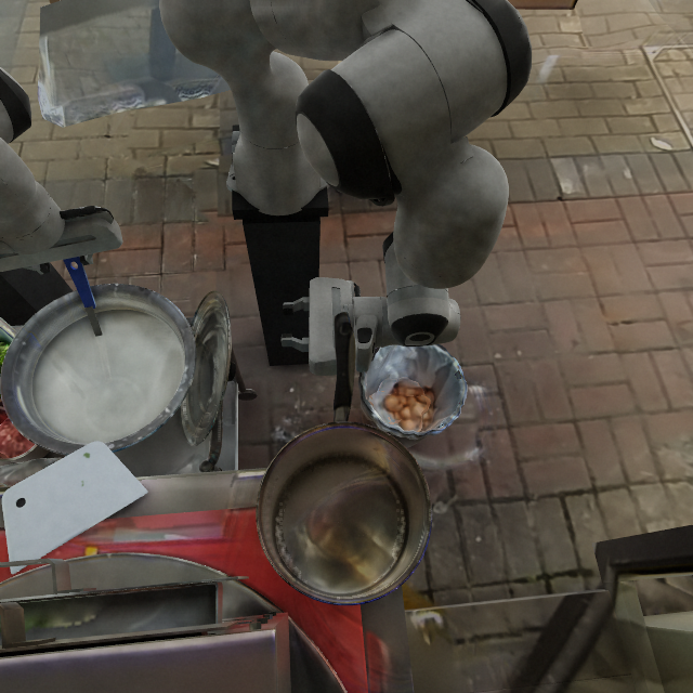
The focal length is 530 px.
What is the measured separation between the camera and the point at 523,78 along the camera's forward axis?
18.00 inches

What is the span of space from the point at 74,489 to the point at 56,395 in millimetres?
346

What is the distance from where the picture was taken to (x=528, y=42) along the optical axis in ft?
1.45

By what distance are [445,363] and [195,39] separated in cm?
91.3

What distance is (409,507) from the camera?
1.959 feet

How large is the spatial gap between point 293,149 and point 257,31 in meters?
0.21

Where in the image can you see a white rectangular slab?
(95,493)

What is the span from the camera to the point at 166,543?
579mm

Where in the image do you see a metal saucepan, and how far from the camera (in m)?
(324, 535), 0.595 m

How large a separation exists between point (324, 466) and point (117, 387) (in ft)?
1.49

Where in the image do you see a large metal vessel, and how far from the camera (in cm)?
[134, 363], 91.2 cm

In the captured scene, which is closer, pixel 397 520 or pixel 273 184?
pixel 397 520

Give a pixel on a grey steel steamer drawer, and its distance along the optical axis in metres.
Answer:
[61,585], 0.366 metres

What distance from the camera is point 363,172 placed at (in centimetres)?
43.6

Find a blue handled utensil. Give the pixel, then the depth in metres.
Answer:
(89, 301), 0.905 metres

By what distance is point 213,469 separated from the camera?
894mm

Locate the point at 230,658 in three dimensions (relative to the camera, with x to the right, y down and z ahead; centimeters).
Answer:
(-5.9, 15.9, 26.9)

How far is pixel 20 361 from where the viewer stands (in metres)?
0.86

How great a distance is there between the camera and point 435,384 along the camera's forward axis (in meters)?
1.40

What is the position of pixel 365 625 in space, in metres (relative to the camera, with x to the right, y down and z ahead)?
(0.020, 0.298, 0.563)

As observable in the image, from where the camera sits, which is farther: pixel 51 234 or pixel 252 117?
pixel 252 117

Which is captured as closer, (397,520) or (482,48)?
(482,48)
